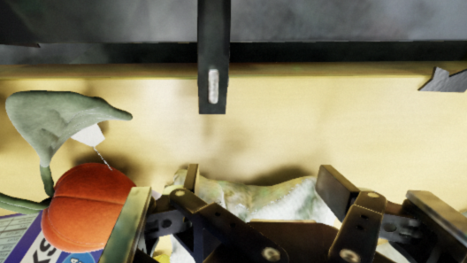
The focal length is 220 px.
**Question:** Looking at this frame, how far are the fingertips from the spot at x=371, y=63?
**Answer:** 13.4 centimeters

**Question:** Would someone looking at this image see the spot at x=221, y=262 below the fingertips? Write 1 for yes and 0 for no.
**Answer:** 1

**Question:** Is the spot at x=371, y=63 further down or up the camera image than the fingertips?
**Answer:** up

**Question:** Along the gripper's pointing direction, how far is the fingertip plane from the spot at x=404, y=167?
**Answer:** 4.4 centimeters

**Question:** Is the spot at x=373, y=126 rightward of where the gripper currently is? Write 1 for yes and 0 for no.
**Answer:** 1

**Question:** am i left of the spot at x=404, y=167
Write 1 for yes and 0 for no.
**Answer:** 1

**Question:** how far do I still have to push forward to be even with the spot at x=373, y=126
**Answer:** 2.9 centimeters

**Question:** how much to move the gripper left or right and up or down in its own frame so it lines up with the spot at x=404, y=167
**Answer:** 15.6 centimeters right, then 1.9 centimeters down

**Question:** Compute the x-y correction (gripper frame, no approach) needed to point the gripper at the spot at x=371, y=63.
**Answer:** 9.9 centimeters right, then 7.7 centimeters up

